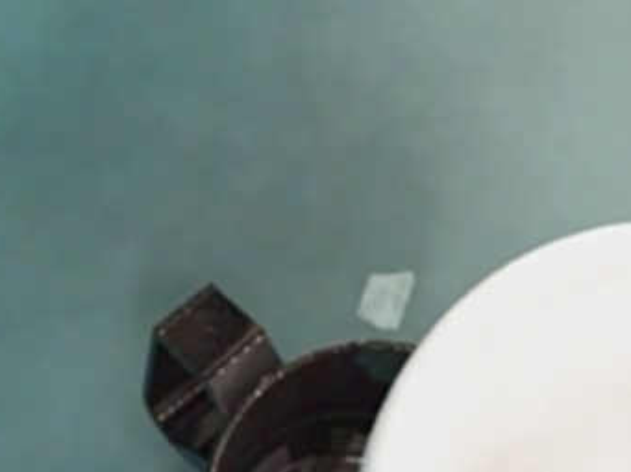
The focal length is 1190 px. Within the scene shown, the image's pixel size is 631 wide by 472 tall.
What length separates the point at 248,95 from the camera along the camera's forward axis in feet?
1.181

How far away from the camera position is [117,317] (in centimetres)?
31.3

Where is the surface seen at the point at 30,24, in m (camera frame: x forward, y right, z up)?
(0.358, -0.085, 0.063)

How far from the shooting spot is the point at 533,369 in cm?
14.3

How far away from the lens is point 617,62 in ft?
1.303

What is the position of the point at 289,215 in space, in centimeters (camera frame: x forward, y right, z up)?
(33.9, -0.7, 0.6)

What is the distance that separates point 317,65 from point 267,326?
0.309 feet

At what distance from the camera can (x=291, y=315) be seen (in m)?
0.322

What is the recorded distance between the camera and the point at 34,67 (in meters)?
0.350

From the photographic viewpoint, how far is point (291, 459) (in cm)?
27.3

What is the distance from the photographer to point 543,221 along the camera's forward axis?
0.355 meters

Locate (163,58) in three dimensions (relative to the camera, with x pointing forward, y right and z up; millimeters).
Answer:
(361, -46, 54)

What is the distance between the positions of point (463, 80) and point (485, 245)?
62 mm

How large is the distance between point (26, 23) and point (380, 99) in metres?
0.109

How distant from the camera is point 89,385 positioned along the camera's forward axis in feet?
0.989
